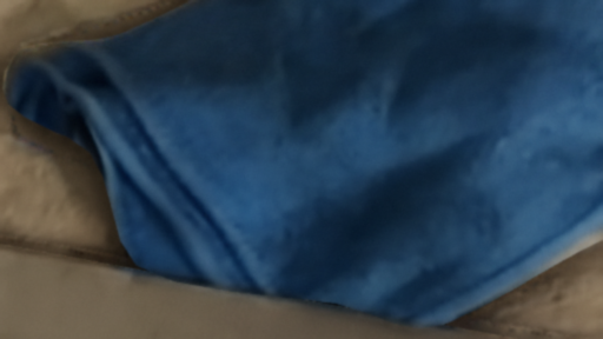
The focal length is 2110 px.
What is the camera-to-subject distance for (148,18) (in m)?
0.556

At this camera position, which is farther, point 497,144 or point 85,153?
point 85,153

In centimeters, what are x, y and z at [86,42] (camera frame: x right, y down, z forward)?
(-5.5, -3.2, 54.0)

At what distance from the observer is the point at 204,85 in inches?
20.66

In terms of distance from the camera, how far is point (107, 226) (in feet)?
1.804

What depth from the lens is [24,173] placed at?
55.3cm

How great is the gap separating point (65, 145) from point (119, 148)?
3.4 centimetres

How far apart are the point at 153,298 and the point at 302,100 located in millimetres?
64

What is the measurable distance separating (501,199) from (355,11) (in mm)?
62

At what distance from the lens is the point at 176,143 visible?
0.523 metres

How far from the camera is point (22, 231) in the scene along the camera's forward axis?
0.550 metres

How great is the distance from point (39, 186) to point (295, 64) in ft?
0.254

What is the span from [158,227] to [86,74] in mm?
43

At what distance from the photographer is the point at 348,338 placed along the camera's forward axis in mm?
536

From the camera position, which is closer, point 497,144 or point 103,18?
point 497,144

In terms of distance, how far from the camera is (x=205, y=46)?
53.2 cm

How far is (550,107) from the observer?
1.715 ft

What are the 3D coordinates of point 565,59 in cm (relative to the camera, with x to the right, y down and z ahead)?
(6.6, -2.7, 52.4)

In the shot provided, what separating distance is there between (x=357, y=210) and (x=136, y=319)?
0.208ft

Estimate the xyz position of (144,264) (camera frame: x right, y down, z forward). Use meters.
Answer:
(-0.040, 0.024, 0.539)
